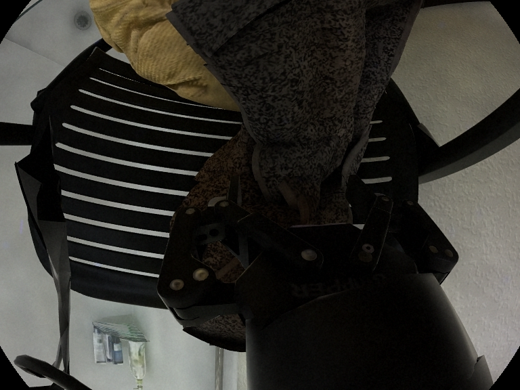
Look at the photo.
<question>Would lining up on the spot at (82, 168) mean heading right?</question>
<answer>no</answer>
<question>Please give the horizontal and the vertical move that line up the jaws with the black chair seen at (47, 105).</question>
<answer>left by 28.1 centimeters, then up by 9.7 centimeters</answer>
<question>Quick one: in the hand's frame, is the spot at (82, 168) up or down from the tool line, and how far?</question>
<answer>up by 1.1 centimeters</answer>
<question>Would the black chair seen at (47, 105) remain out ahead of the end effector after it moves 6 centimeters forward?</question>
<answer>no</answer>
